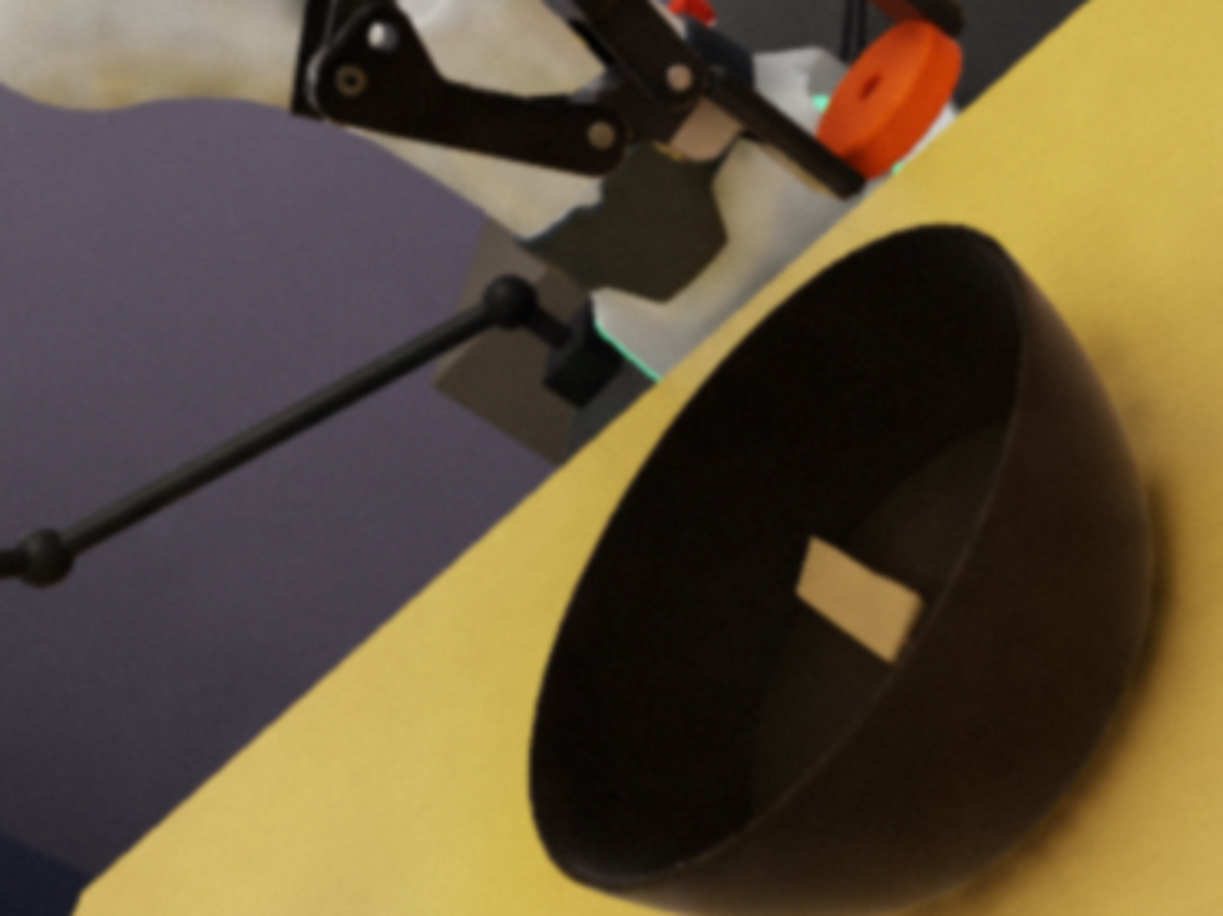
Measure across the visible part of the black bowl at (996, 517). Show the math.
Physical span ≈ 14.2 cm
Edges: (665, 912), (1061, 317)
Apparent span = √((1061 - 665)² + (912 - 317)²) = 715 px
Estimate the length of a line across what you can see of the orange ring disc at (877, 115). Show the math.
Physical span ≈ 3.2 cm
Edges: (843, 161), (939, 33)
Apparent span = √((939 - 843)² + (161 - 33)²) = 160 px
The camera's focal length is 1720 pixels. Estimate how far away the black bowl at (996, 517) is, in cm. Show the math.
Distance from the camera = focal length · physical span / apparent span = 1720 · 14.2 / 715 = 34.2 cm
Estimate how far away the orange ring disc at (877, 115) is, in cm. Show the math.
Distance from the camera = focal length · physical span / apparent span = 1720 · 3.2 / 160 = 34.4 cm
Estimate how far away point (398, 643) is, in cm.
76.9
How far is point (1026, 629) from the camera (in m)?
0.324
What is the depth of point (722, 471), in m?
0.470
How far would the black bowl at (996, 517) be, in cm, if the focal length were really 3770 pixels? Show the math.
Distance from the camera = focal length · physical span / apparent span = 3770 · 14.2 / 715 = 74.9 cm
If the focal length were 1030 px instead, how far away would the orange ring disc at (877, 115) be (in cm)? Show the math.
Distance from the camera = focal length · physical span / apparent span = 1030 · 3.2 / 160 = 20.6 cm
